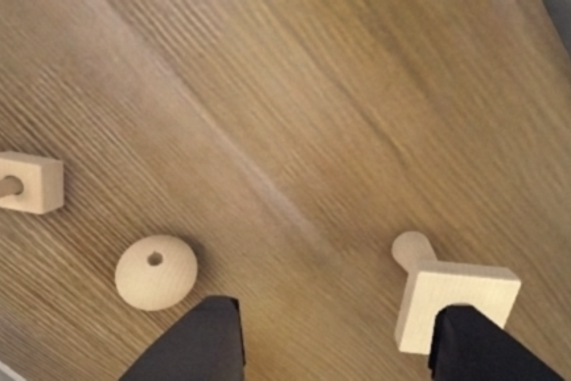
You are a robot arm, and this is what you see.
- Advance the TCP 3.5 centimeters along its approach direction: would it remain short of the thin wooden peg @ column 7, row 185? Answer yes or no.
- Yes
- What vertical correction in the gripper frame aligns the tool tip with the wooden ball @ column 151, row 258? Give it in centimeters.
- The gripper should go 2.2 centimeters down.
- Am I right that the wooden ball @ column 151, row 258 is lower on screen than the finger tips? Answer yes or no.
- No.
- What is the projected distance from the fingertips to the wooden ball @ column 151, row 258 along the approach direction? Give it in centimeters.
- Close to 7.6 centimeters.
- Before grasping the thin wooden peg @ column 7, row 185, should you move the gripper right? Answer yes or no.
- No
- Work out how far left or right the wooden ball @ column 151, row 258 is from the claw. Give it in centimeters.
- My estimate is 9.2 centimeters left.
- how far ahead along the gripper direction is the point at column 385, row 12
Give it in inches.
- I'd say 4.4 inches.
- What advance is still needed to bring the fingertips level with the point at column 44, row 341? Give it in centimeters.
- The point at column 44, row 341: 10.1 centimeters.
